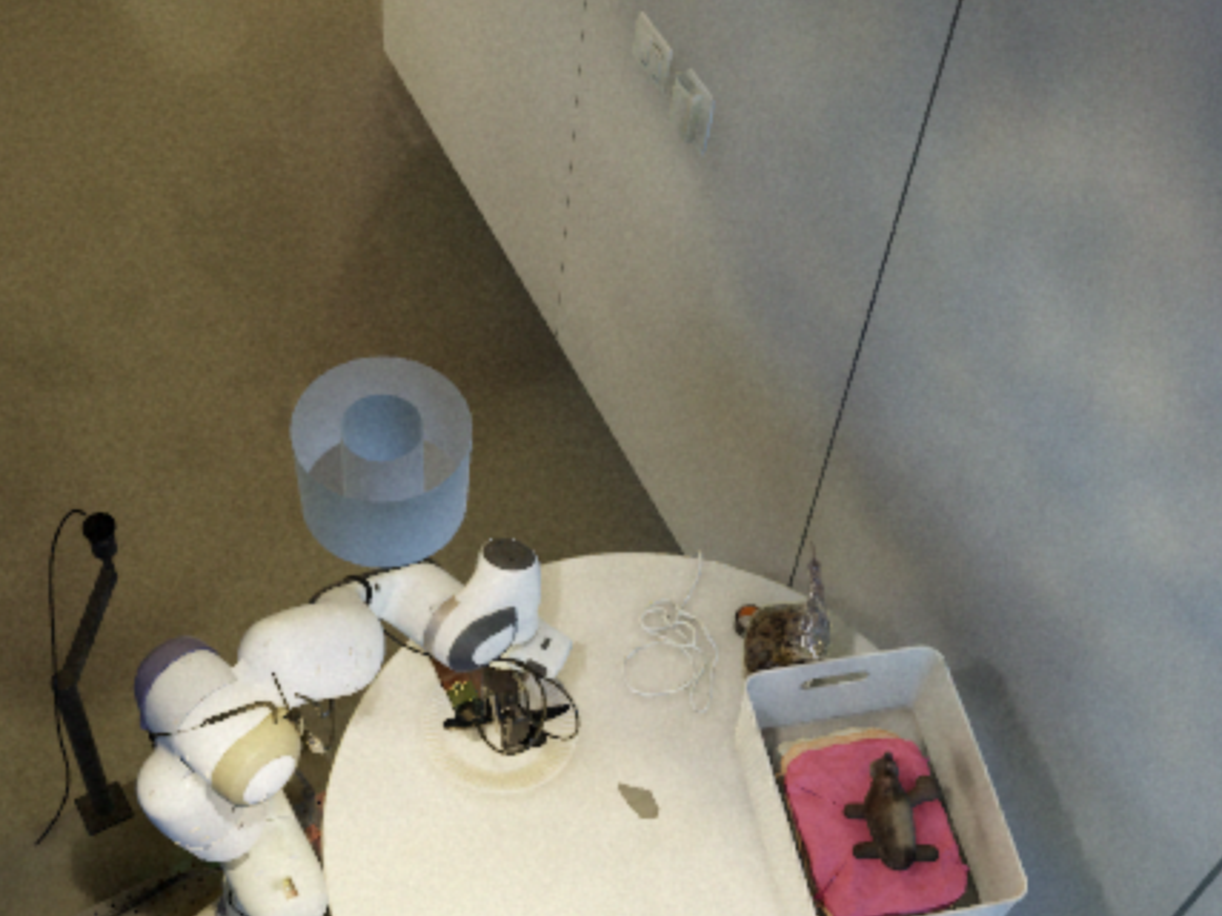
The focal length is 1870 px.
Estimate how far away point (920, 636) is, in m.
3.200
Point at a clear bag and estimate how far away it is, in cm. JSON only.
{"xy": [785, 631], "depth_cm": 260.5}
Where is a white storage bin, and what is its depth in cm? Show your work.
Location: (937, 725)
Opposite edges: (761, 837), (986, 770)
Size in the image = sqrt((986 - 761)**2 + (837 - 770)**2) = 235 px
Physical size ~ 31.7 cm
Depth = focal length * physical size / size in the image = 1870 * 31.7 / 235 = 252.3 cm
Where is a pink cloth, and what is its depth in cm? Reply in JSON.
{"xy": [822, 808], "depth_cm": 253.6}
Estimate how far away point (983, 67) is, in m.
2.465
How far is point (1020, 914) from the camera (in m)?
3.197
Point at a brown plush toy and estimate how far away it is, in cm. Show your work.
Location: (894, 817)
Opposite edges: (890, 749), (890, 867)
Size in the image = 867 - 749 = 118 px
Physical size ~ 15.8 cm
Depth = focal length * physical size / size in the image = 1870 * 15.8 / 118 = 250.4 cm
